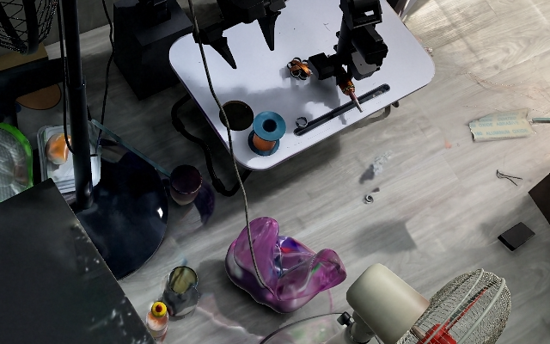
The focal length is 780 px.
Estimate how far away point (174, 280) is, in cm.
187.3
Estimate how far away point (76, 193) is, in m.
1.80
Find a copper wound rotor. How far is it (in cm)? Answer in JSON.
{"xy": [345, 80], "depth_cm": 185.0}
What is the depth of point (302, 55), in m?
1.92
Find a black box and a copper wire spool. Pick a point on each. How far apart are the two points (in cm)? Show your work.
Black box: pixel (516, 231), depth ≈ 208.9 cm
Copper wire spool: pixel (267, 128), depth ≈ 177.1 cm
Difference across the image ≈ 71.1 cm
Depth difference = 208.9 − 177.1 = 31.8 cm
Distance = √(difference across the image² + depth difference²) = √(71.1² + 31.8²) = 77.9 cm
